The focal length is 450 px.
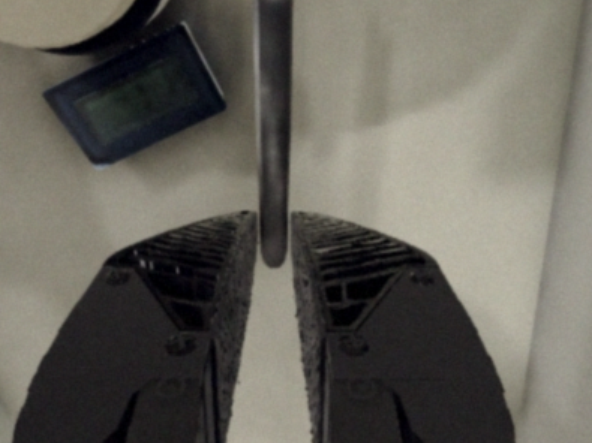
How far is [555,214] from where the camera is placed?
212 millimetres

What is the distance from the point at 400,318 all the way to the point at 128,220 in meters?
0.135

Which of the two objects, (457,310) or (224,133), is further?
(224,133)

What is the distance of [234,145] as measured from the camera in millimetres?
170

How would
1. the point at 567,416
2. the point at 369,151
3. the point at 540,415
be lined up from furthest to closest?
the point at 540,415
the point at 567,416
the point at 369,151

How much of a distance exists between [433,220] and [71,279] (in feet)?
0.519

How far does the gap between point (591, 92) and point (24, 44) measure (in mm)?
190

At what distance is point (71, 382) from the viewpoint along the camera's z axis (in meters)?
0.063

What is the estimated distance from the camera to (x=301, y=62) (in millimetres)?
157

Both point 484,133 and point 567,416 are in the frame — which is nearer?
point 484,133

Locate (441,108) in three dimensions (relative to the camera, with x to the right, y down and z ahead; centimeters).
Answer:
(5.7, -4.5, 17.5)

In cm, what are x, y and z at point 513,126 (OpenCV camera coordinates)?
(8.9, -4.0, 18.5)

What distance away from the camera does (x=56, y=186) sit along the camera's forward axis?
0.551ft

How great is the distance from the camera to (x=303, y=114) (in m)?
0.168

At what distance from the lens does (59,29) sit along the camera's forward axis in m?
0.095

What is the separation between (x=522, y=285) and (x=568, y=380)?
0.049 m

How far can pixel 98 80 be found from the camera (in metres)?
0.134
